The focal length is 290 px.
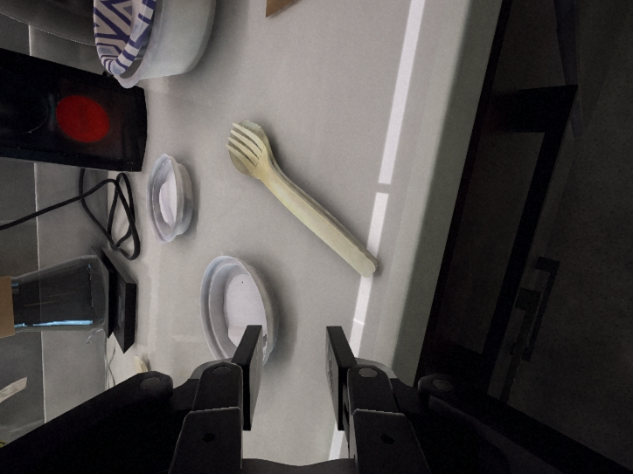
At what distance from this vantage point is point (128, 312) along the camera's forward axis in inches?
16.22

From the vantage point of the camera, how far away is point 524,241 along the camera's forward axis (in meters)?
0.208

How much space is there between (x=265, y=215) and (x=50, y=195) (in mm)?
482

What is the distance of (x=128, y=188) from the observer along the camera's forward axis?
406 mm

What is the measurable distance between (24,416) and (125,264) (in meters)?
0.384

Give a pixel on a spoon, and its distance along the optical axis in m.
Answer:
[259, 133], 0.202 m

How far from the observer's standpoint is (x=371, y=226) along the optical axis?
0.154 metres

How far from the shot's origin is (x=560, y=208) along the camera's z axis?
2.593 ft

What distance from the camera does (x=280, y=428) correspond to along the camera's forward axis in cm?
21.1

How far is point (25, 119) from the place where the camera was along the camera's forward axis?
10.86 inches

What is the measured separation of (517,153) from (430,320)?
0.529 feet

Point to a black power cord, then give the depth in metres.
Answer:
[116, 182], 0.432 metres

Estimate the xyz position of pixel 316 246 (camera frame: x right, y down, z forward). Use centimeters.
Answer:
(-0.2, 0.6, 17.9)

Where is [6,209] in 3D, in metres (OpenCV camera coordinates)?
(-0.508, -0.046, 0.421)

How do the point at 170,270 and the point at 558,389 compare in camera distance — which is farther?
the point at 558,389

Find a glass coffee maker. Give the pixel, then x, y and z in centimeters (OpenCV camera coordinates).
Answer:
(29,298), at (-41.9, 8.8, 38.0)

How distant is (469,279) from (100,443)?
0.230m

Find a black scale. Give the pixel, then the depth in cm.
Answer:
(123, 293), 40.4 cm

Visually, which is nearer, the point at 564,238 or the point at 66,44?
the point at 66,44

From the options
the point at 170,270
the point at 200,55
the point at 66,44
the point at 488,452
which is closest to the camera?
the point at 488,452

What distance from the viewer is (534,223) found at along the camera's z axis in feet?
0.670
